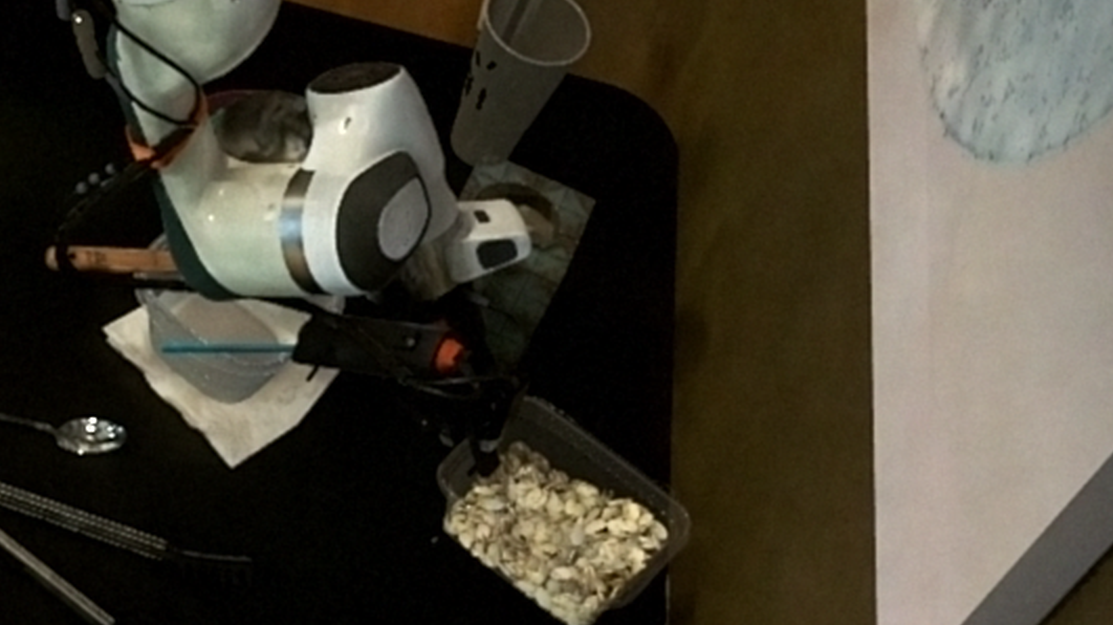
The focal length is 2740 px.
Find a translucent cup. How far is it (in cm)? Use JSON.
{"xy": [548, 49], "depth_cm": 250.4}
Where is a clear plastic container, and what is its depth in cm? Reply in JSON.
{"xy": [470, 533], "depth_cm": 213.6}
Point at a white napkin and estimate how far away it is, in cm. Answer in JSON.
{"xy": [296, 395], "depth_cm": 234.1}
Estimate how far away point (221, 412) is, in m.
2.312
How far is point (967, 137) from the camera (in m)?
1.754
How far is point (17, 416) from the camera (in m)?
2.263
